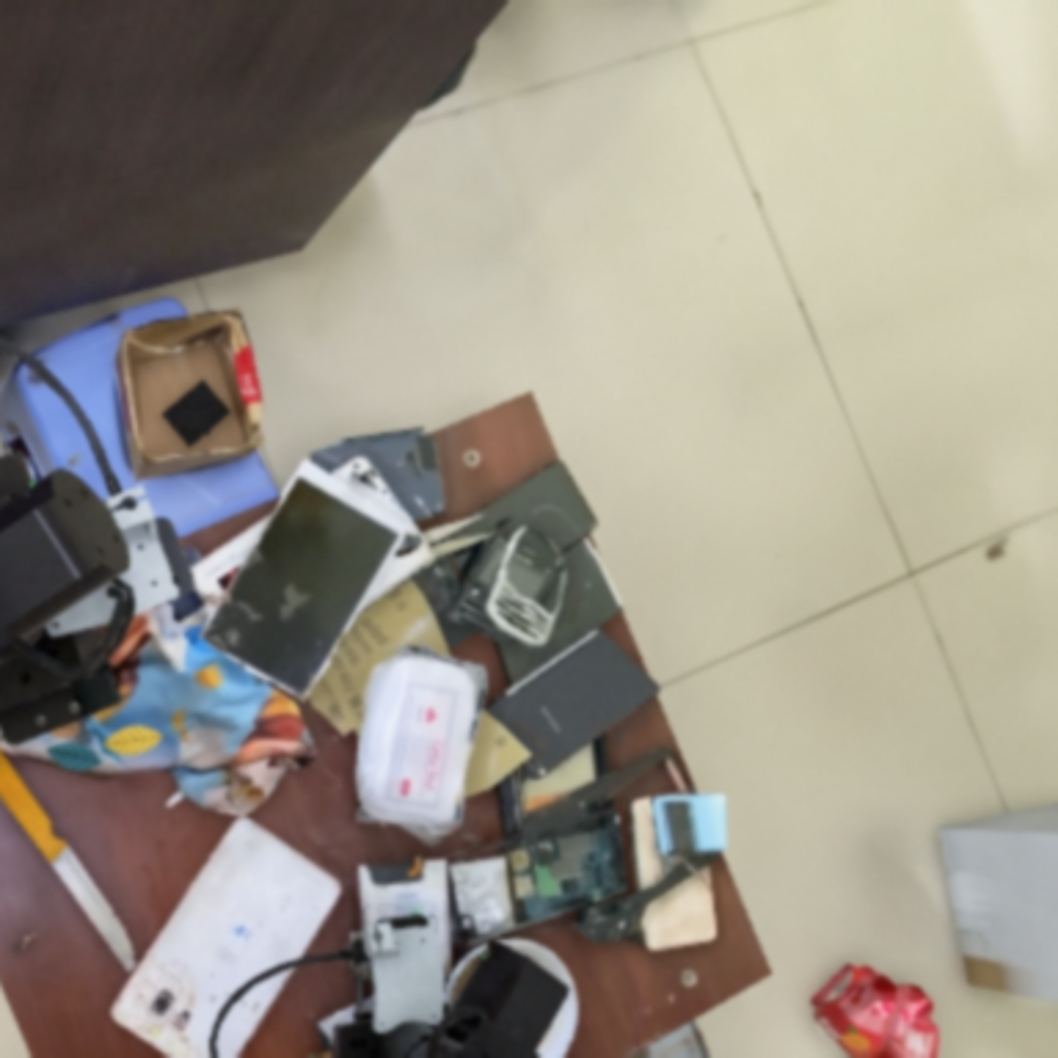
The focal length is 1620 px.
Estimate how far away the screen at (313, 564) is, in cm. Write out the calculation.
True size ≈ 16.9 cm
Endpoints: (250, 671), (356, 493)
Size in pixels = √((356 - 250)² + (671 - 493)²) = 207 px
Depth = focal length × true size / size in pixels = 1620 × 16.9 / 207 = 132.3 cm
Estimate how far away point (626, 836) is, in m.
1.37
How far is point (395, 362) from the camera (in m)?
1.52
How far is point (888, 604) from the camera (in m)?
1.64
